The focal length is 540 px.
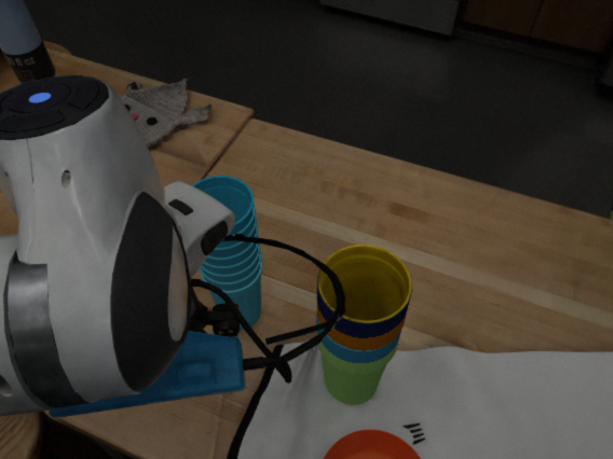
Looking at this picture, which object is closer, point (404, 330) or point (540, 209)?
point (404, 330)

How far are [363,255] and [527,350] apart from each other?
12.55 inches

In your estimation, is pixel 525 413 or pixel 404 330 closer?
pixel 525 413

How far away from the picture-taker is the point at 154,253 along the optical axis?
27.5 cm

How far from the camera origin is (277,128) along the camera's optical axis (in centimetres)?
98.4

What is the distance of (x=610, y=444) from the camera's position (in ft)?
2.04

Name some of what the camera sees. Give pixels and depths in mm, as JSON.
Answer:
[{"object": "water bottle", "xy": [21, 54], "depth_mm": 932}, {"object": "blue cup", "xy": [364, 355], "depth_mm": 520}]

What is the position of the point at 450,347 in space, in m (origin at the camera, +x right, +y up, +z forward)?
(0.186, -0.152, 0.691)

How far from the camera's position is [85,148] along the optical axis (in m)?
0.27

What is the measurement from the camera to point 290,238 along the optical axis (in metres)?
0.82

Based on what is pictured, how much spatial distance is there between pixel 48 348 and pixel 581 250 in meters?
0.77

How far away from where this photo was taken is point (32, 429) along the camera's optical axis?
944mm

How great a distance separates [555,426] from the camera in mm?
638

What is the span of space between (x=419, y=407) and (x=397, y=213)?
1.033ft

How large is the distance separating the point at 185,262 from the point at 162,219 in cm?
4.3

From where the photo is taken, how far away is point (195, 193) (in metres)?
0.44

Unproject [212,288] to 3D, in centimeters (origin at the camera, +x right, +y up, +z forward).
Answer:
(-7.6, -4.7, 42.9)

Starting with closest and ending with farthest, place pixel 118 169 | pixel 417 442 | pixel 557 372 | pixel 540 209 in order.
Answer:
pixel 118 169
pixel 417 442
pixel 557 372
pixel 540 209
